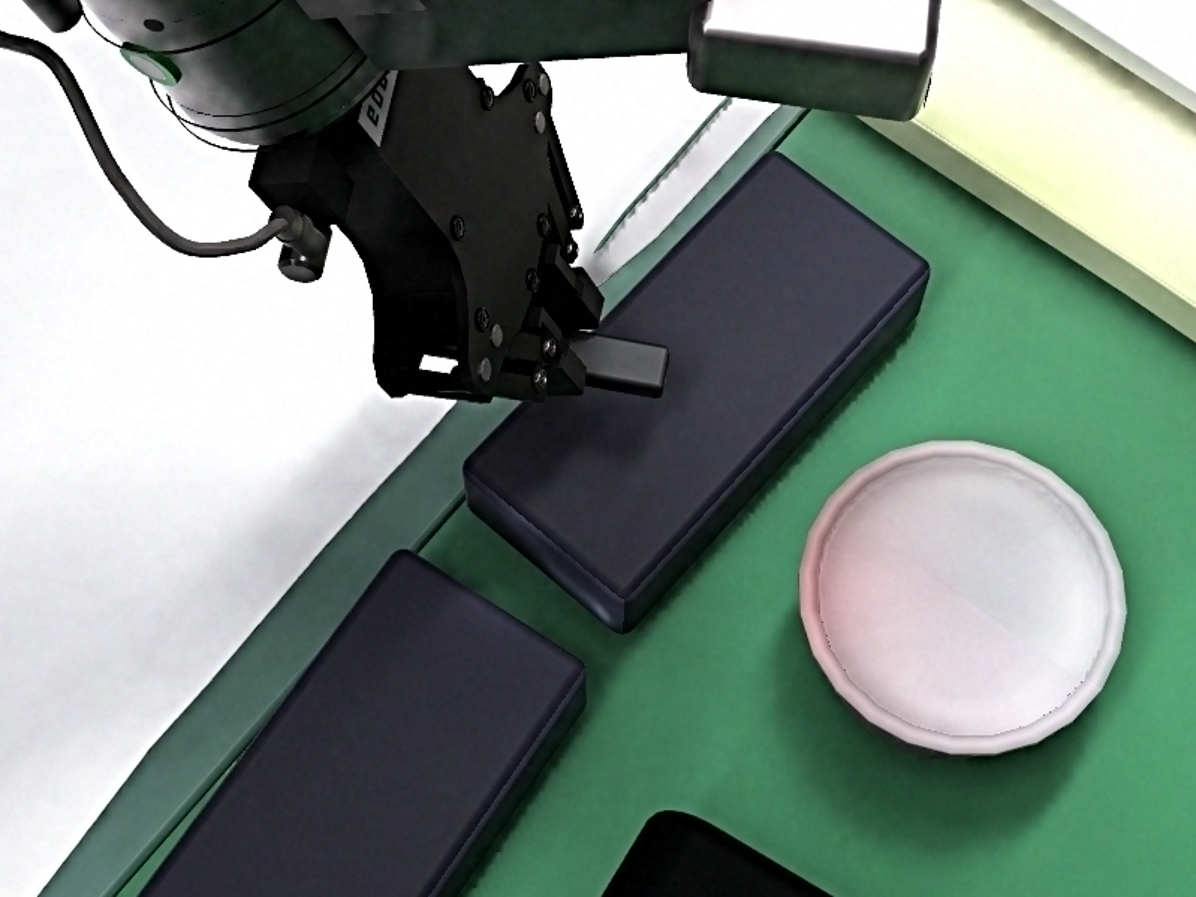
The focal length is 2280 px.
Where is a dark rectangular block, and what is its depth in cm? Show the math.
Position in the image: (825, 283)
Opposite edges: (532, 562), (855, 206)
Apparent size = √((855 − 532)² + (562 − 206)²) = 481 px
Real size ≈ 14.1 cm
Distance from the camera = focal length × real size / apparent size = 2280 × 14.1 / 481 = 66.8 cm
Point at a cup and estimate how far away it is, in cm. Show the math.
Position in the image: (997, 626)
Opposite edges: (874, 459), (1049, 734)
Apparent size = √((1049 − 874)² + (734 − 459)²) = 326 px
Real size ≈ 8.6 cm
Distance from the camera = focal length × real size / apparent size = 2280 × 8.6 / 326 = 60.1 cm
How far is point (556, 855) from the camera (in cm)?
61.1
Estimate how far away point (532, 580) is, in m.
0.65
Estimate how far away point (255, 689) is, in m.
0.63
